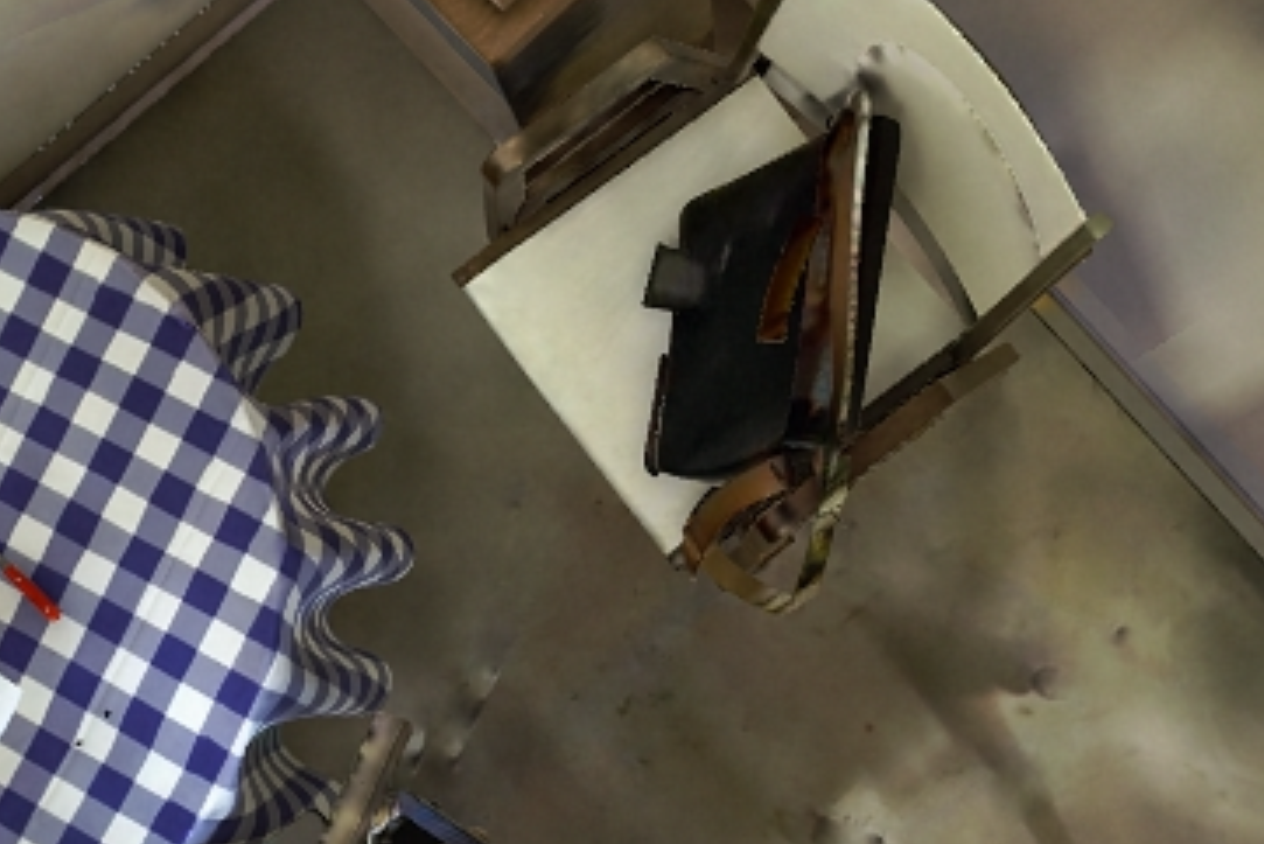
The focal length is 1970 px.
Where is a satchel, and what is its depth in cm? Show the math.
Pixel: (751, 253)
Endpoints: (720, 584), (781, 154)
Size in the image = sqrt((781 - 720)^2 + (584 - 154)^2) = 434 px
True size ≈ 52.6 cm
Distance = focal length * true size / size in the image = 1970 * 52.6 / 434 = 238.8 cm
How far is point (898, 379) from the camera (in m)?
2.334
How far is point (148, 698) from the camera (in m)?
2.256
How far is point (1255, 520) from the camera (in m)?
2.739
